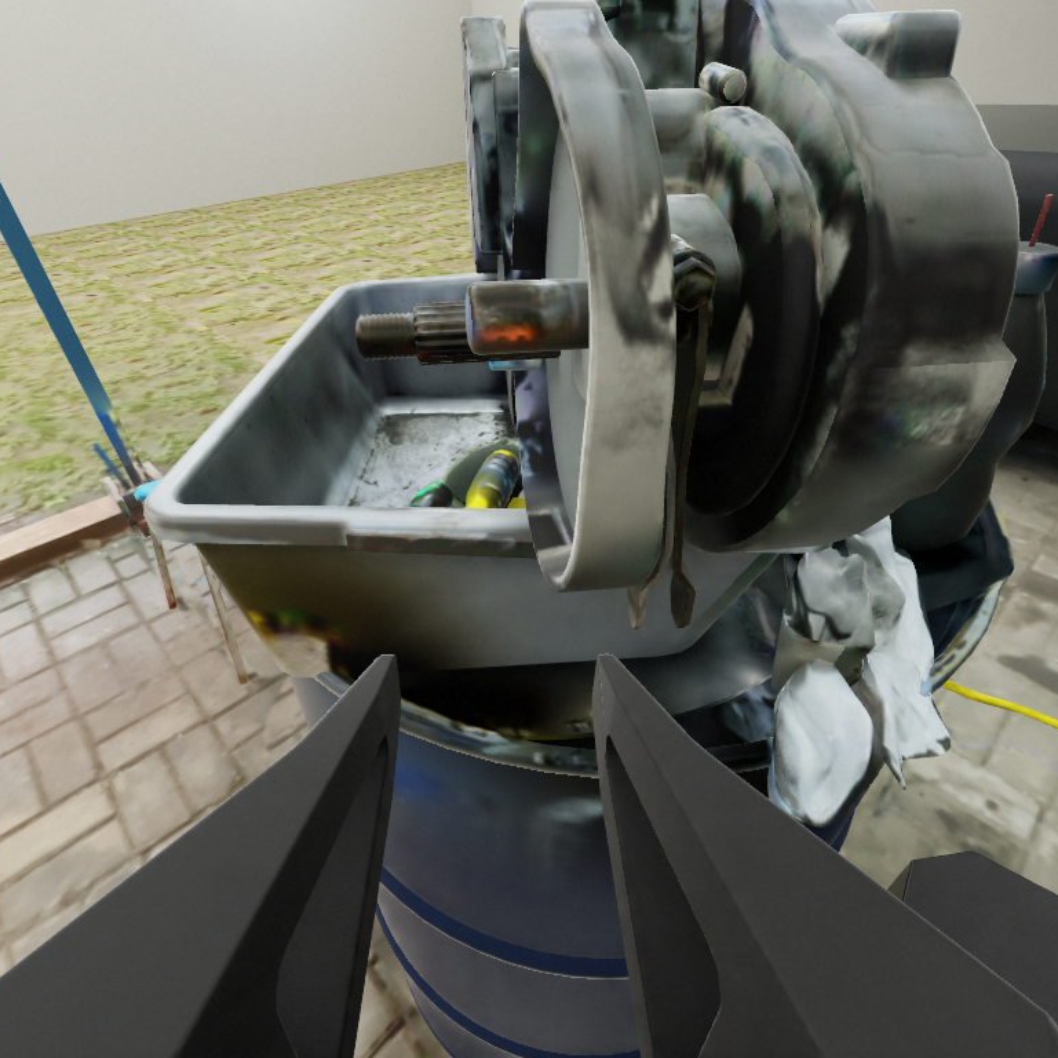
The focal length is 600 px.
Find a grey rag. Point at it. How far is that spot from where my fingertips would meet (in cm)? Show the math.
Where the fingertips would meet: at (496, 678), depth ≈ 11.8 cm
Grey rag: at (842, 598), depth ≈ 28.9 cm
Ahead = object depth - fingertip depth = 28.9 - 11.8 = 17.1 cm
Right of the fingertips ≈ 16.7 cm
Down from the fingertips ≈ 0.4 cm
Distance = √(ahead² + right² + down²) = √(17.1² + 16.7² + 0.4²) = 23.9 cm
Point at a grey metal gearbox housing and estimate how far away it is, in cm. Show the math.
Location: (780, 309)
Edges: (366, 314), (1008, 314)
Apparent span = 1008 - 366 = 642 px
True span ≈ 14.9 cm
Distance = focal length · true span / apparent span = 600 · 14.9 / 642 = 13.9 cm
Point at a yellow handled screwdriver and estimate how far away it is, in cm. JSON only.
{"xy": [499, 481], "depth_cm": 42.7}
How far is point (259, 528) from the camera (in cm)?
24.1
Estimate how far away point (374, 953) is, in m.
0.950
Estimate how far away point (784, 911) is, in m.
0.054
